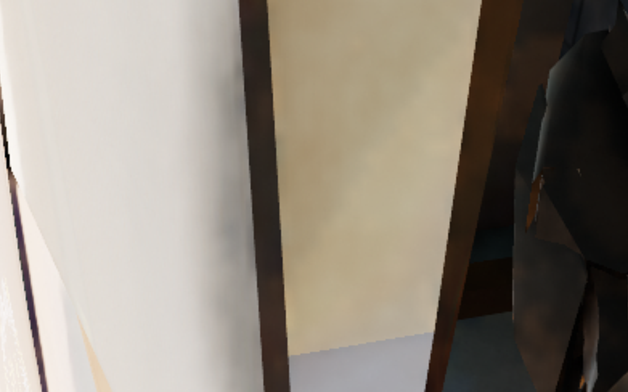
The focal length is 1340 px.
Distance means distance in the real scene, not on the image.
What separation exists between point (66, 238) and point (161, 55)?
12.4 cm

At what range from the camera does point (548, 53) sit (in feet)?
5.75

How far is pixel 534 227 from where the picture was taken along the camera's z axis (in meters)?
0.12

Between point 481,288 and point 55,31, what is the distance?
152.2 centimetres

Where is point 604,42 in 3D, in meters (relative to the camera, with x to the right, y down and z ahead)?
(0.025, -0.013, 0.118)

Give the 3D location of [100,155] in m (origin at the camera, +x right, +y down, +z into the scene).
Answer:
(-0.032, -0.006, 0.202)

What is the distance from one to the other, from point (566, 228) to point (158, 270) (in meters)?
0.07

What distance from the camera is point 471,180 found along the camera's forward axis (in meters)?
0.33

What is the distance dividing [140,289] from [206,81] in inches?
2.44

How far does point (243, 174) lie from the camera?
0.387ft

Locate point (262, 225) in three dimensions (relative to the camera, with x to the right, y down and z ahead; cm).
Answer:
(-0.5, 0.3, 11.7)

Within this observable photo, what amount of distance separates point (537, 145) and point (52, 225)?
0.19m

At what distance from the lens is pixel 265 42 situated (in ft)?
0.37

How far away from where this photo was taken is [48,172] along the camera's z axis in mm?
279

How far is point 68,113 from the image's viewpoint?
0.23 m

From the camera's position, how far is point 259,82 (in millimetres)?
114

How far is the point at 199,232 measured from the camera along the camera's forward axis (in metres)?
0.14
